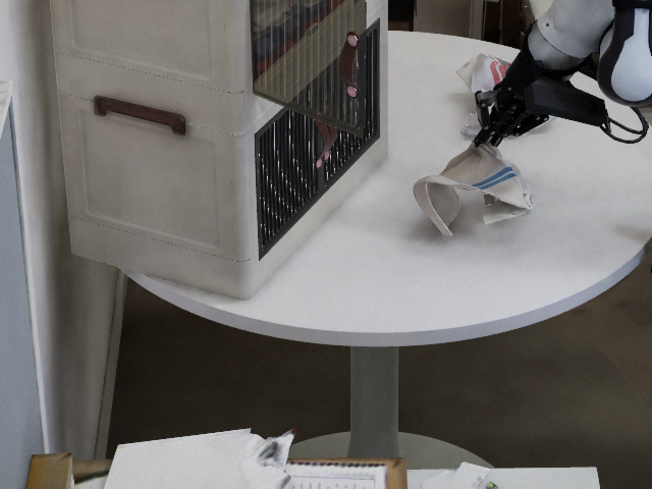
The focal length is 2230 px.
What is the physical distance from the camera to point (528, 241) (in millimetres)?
3274

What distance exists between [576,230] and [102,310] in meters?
1.09

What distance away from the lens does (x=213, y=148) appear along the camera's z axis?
3035 millimetres

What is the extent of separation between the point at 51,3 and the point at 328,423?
131.6 centimetres

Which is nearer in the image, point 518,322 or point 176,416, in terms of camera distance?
point 518,322

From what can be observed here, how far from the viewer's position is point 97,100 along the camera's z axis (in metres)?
3.08

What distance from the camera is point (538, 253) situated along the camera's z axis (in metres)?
3.25

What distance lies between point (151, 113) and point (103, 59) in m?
0.10

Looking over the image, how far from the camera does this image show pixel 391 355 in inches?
142.80

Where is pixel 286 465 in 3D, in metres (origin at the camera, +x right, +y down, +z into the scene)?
(-0.048, 0.267, 2.706)

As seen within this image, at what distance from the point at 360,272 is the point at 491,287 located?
0.19m

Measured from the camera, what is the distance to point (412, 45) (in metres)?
3.80

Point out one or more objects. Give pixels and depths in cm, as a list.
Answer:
- white crumpled wrapper (264,453): 270.2 cm
- blue striped towel (498,183): 322.6 cm
- brown box (396,472): 269.6 cm

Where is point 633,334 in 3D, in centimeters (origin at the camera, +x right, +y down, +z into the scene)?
(59.8, 17.6, 434.8)

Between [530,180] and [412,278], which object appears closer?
[412,278]

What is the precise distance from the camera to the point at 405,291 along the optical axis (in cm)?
316.5

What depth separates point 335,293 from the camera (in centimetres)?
316.2

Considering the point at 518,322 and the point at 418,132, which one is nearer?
the point at 518,322
